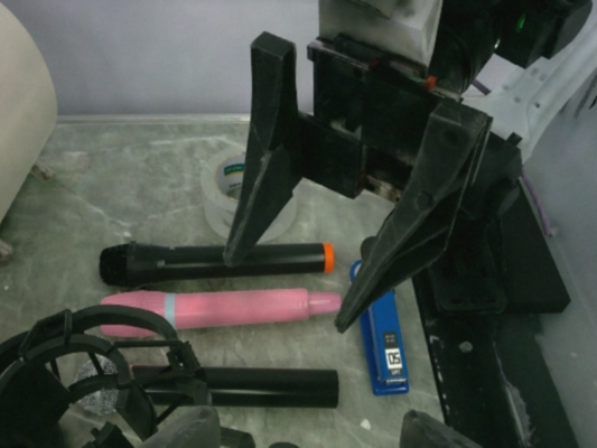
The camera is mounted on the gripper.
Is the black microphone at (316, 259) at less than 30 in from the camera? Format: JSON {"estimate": true}
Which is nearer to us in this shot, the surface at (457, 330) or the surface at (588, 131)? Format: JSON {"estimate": "surface at (457, 330)"}
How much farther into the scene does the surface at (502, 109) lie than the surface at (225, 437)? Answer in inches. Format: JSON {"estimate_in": 12.0}
